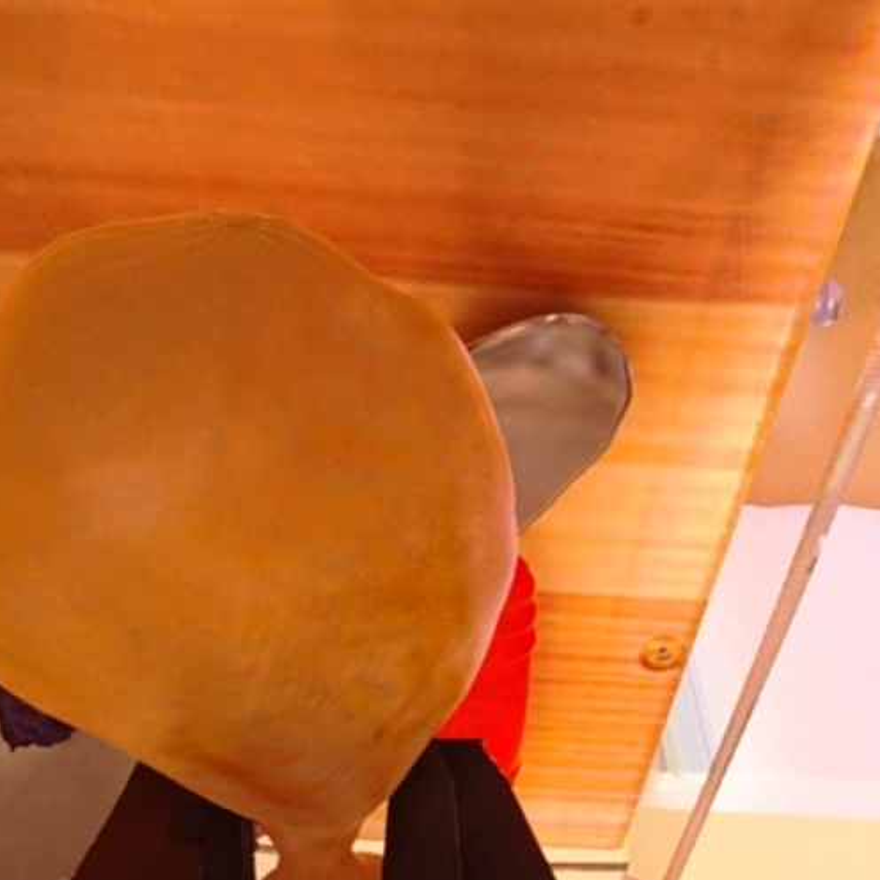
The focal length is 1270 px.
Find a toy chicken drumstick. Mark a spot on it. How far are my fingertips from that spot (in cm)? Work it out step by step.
Where the fingertips would meet: pixel (325, 800), depth ≈ 15.1 cm
Toy chicken drumstick: pixel (240, 460), depth ≈ 8.9 cm
Forward = object depth - fingertip depth = 8.9 - 15.1 = -6.2 cm
Right of the fingertips ≈ -0.3 cm
Down from the fingertips ≈ -3.5 cm
Straight-line distance = √(forward² + right² + down²) = √((-6.2)² + (-0.3)² + (-3.5)²) = 7.1 cm
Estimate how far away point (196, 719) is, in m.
0.100
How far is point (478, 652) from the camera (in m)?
0.116
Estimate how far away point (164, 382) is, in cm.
8.8
